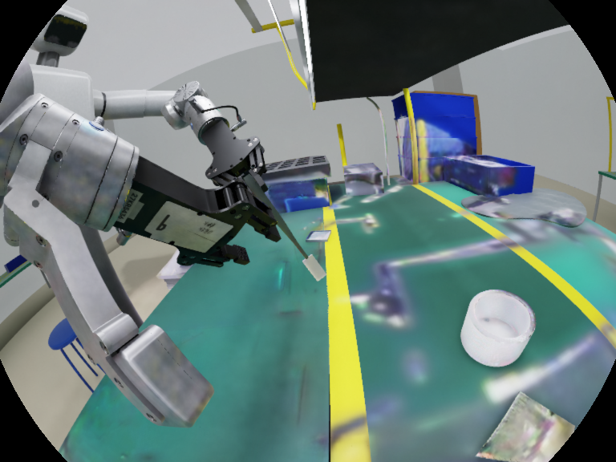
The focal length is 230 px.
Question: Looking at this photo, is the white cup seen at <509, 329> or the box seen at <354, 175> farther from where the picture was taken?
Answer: the box

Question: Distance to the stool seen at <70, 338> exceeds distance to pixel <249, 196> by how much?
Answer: about 15 inches

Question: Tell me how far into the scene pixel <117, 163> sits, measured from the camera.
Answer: about 3 inches

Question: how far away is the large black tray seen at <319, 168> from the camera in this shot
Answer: about 32 inches

